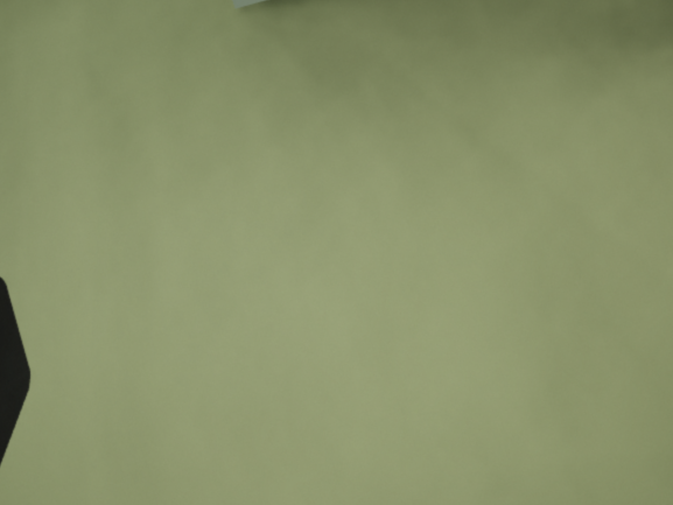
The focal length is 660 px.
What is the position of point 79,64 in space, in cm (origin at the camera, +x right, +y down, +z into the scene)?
(-27.6, -20.2, 72.5)

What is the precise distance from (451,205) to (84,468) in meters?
0.405

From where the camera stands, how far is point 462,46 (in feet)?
2.030

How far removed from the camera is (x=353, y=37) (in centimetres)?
65.0

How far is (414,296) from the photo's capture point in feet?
1.868

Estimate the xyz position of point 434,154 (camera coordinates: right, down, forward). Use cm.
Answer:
(8.9, -8.9, 59.8)

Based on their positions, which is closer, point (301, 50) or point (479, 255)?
point (479, 255)

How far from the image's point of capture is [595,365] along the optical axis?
51.9cm

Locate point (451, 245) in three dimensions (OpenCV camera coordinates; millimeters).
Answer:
(100, -6, 573)

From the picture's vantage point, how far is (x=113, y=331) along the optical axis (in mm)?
632

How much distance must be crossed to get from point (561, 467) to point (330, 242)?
0.268 meters

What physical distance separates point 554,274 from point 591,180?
0.291 ft

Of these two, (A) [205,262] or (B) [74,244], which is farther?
(B) [74,244]

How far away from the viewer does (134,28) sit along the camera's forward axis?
71.9 centimetres

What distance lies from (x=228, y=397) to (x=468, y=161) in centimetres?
29.9

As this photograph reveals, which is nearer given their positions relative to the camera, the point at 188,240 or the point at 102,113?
the point at 188,240

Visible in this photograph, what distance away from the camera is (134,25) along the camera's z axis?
0.720 meters

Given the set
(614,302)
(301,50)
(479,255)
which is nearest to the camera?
(614,302)

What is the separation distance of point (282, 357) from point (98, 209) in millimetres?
250

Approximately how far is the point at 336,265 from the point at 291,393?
0.390 ft

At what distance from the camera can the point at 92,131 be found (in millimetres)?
698

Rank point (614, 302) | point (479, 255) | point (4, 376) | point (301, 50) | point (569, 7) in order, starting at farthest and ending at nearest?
point (301, 50) > point (569, 7) > point (479, 255) > point (614, 302) > point (4, 376)

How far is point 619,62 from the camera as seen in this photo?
57.7 cm
